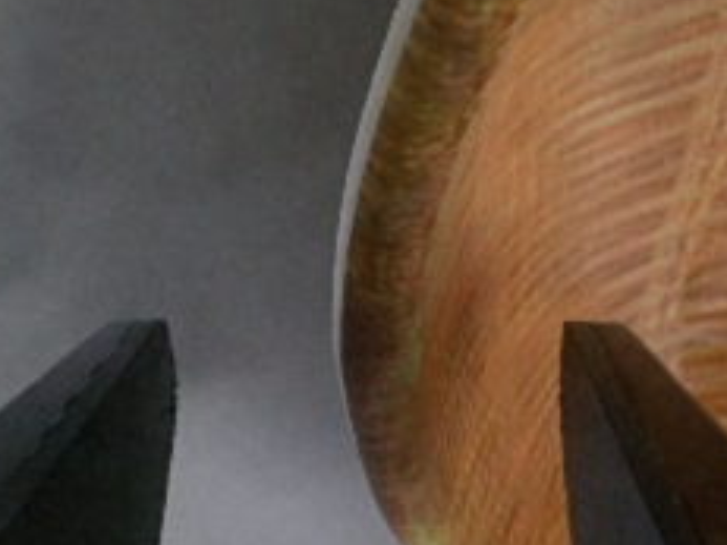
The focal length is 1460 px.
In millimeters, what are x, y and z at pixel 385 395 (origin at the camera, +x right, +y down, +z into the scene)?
(2, 11, 129)

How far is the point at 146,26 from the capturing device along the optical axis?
13.6cm

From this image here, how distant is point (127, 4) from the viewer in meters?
0.13

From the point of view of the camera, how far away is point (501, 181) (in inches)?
5.93

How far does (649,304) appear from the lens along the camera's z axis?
7.68 inches

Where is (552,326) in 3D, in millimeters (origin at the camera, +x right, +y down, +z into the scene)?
(23, 7, 181)

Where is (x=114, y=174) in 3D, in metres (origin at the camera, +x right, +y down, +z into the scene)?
(-0.026, -0.010, 0.151)

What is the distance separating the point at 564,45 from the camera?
14.4cm

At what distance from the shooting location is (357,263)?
113mm

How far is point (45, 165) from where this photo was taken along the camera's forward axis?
146mm

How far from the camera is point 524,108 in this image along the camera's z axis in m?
0.14

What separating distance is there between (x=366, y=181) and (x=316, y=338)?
8.9cm

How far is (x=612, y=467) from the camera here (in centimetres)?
11.4
